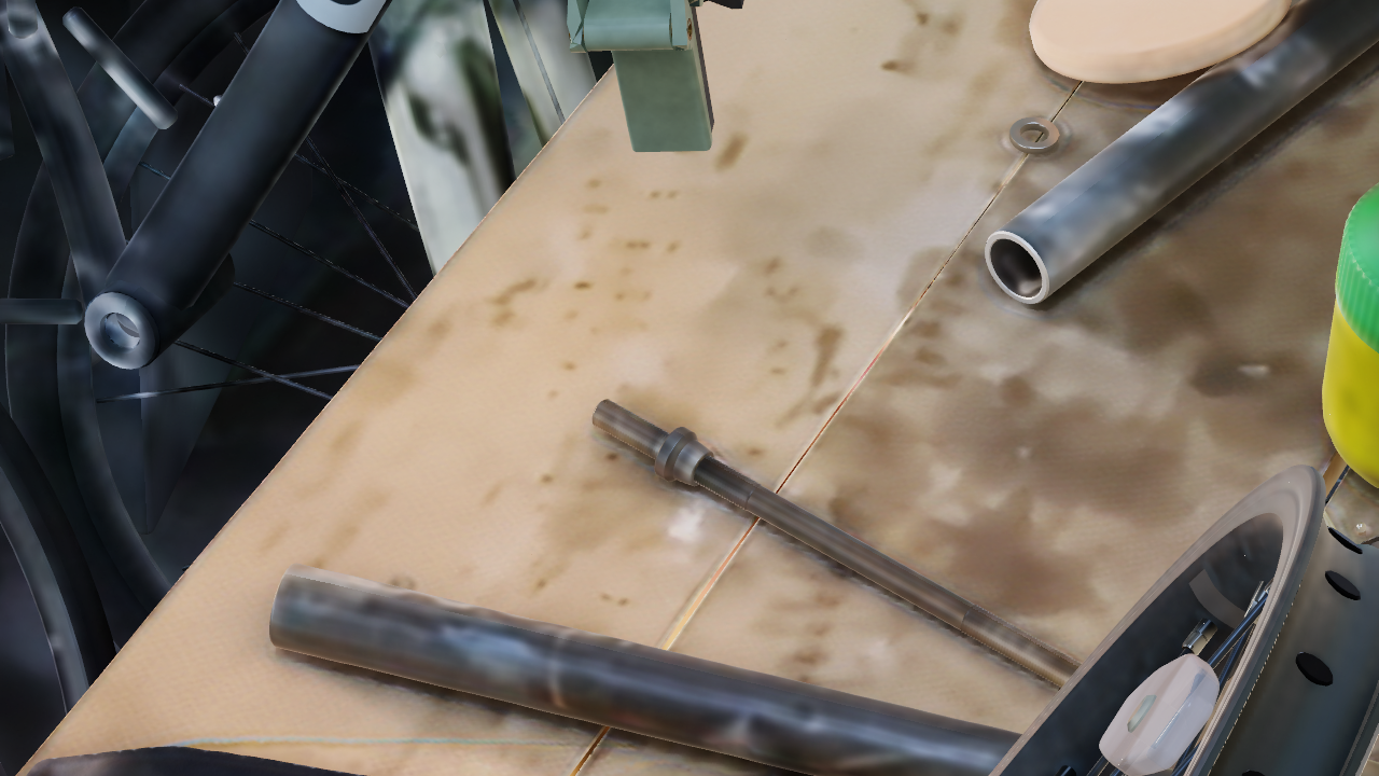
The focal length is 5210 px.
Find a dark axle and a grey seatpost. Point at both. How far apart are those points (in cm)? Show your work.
Dark axle: pixel (749, 495), depth ≈ 158.9 cm
Grey seatpost: pixel (1331, 26), depth ≈ 173.5 cm
Gap across the image ≈ 24.8 cm
Depth gap = 173.5 − 158.9 = 14.6 cm
Distance = √(gap across the image² + depth gap²) = √(24.8² + 14.6²) = 28.8 cm
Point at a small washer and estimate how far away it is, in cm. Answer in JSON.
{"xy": [1032, 147], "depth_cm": 172.5}
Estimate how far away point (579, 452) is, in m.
1.617
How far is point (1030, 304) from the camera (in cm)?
167.4
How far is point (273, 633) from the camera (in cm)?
153.6
